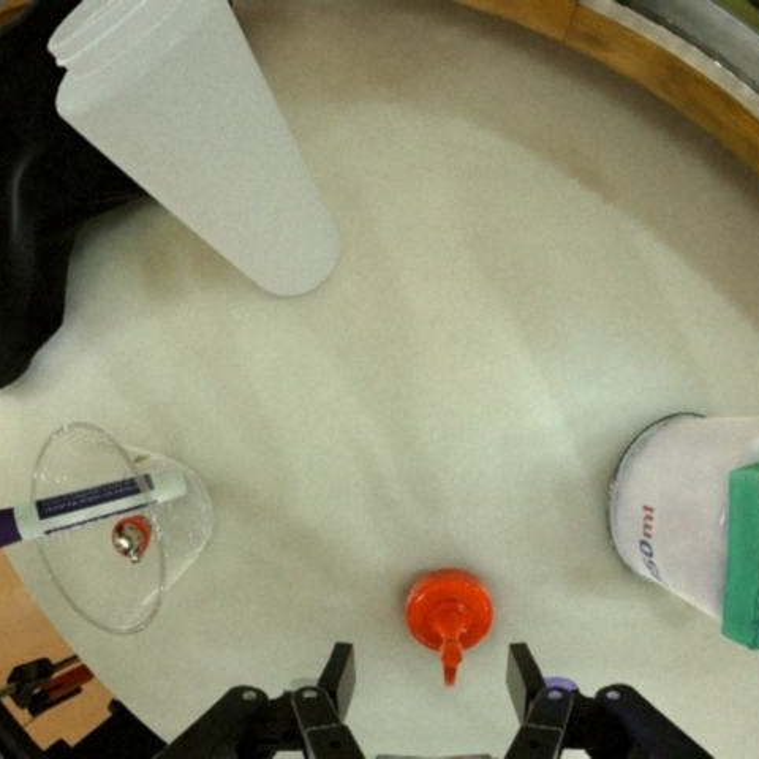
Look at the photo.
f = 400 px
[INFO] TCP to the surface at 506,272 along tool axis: 3 cm.
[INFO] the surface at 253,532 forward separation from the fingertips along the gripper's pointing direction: 4 cm.
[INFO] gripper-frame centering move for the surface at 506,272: Right: 4 cm, up: 18 cm.
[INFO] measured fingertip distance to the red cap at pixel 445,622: 2 cm.
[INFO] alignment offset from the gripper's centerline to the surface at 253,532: Left: 9 cm, up: 5 cm.
